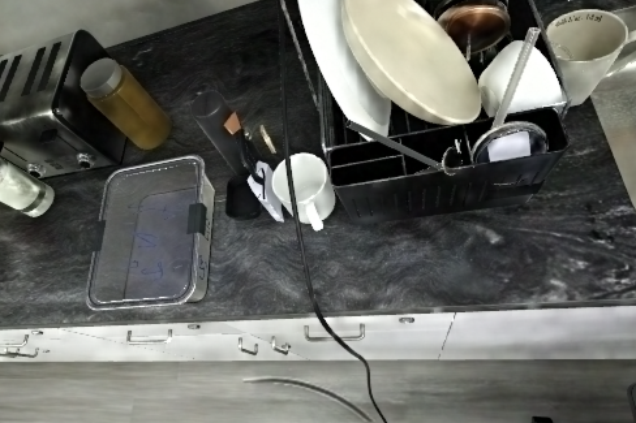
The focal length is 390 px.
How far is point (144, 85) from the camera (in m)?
0.972
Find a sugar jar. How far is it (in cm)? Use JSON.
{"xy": [31, 190], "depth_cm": 85.8}
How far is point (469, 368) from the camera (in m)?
1.246
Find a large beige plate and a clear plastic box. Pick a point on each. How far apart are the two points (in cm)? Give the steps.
Large beige plate: pixel (399, 47), depth ≈ 51.2 cm
Clear plastic box: pixel (166, 246), depth ≈ 65.1 cm
Gap across the image ≈ 43.1 cm
Depth gap = 65.1 − 51.2 = 13.9 cm
Straight-line distance = √(gap across the image² + depth gap²) = √(43.1² + 13.9²) = 45.3 cm
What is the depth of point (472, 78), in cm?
53.1
